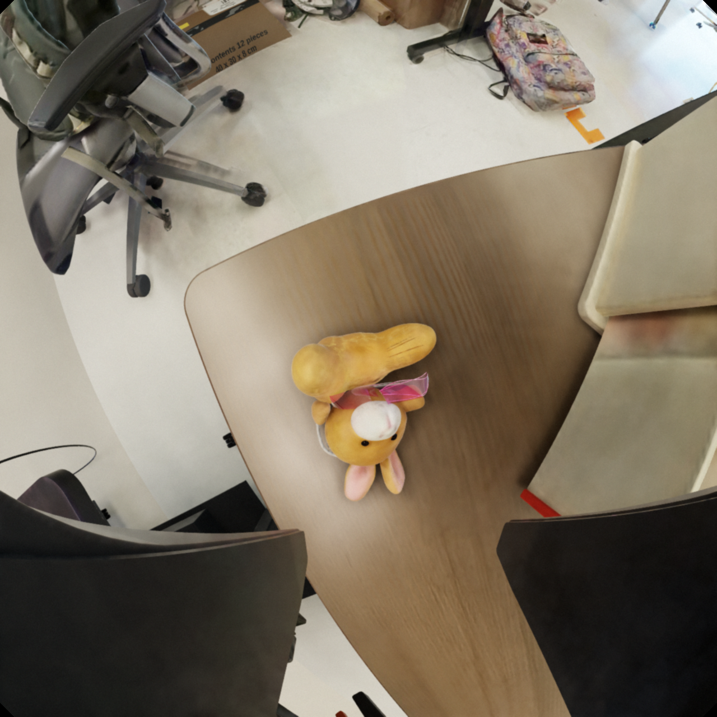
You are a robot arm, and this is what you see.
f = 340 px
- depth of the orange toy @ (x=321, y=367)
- 4.6 in
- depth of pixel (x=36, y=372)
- 33.7 in
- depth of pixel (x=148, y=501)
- 34.3 in
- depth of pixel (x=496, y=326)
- 6.3 in
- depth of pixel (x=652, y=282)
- 4.3 in
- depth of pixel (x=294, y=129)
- 33.7 in
